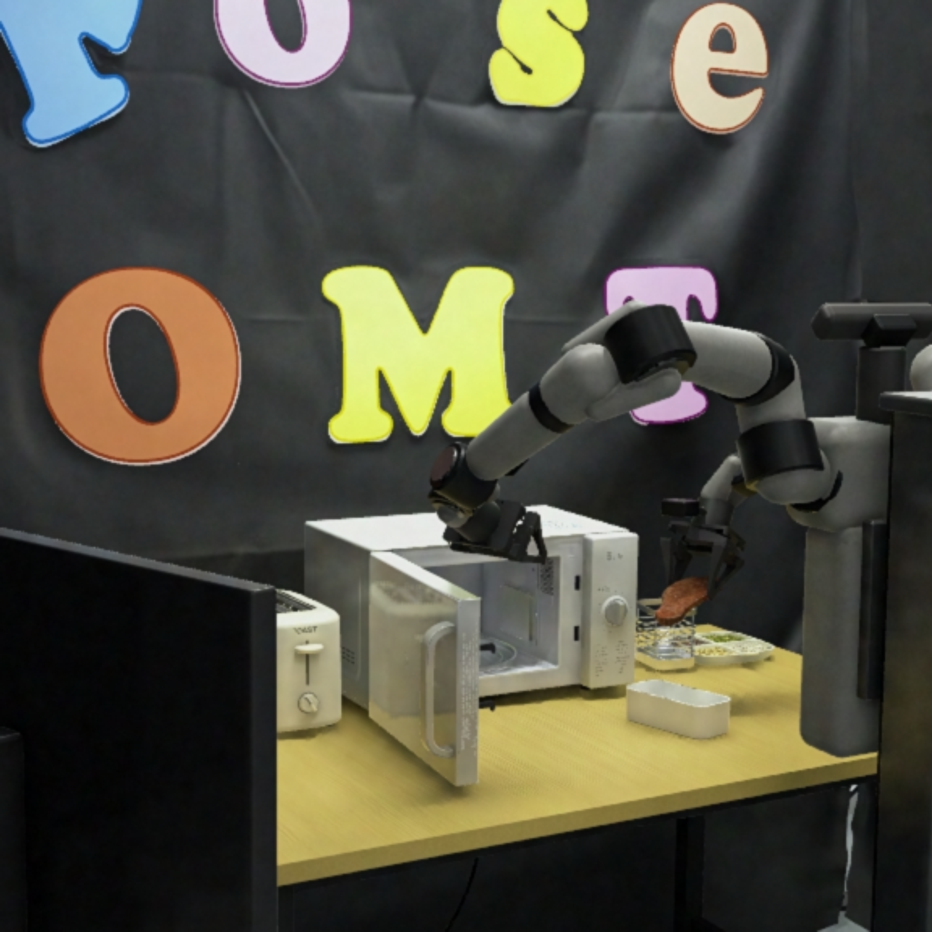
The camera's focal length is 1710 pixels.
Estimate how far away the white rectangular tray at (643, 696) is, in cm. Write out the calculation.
Physical span ≈ 15.9 cm
Opposite edges: (626, 696), (729, 722)
Apparent span = √((729 − 626)² + (722 − 696)²) = 106 px
Depth = focal length × physical span / apparent span = 1710 × 15.9 / 106 = 256.5 cm
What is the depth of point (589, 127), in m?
3.066
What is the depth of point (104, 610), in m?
1.137
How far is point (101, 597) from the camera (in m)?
1.138
